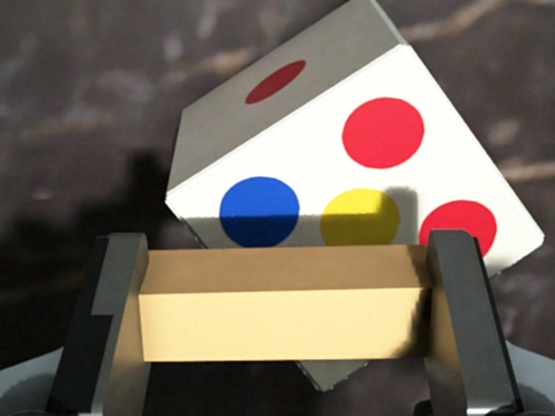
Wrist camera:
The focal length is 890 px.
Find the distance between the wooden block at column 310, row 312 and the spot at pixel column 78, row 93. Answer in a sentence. Measured point to point, the wooden block at column 310, row 312 and the spot at pixel column 78, row 93 are 108 mm apart.
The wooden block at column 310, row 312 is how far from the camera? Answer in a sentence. The estimated depth of the wooden block at column 310, row 312 from the camera is 135 mm.
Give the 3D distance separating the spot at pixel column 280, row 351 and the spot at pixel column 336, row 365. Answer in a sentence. distance from the spot at pixel column 280, row 351 to the spot at pixel column 336, row 365 is roughly 50 mm
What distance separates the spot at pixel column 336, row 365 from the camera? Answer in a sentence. Judging by eye, the spot at pixel column 336, row 365 is 185 mm from the camera.
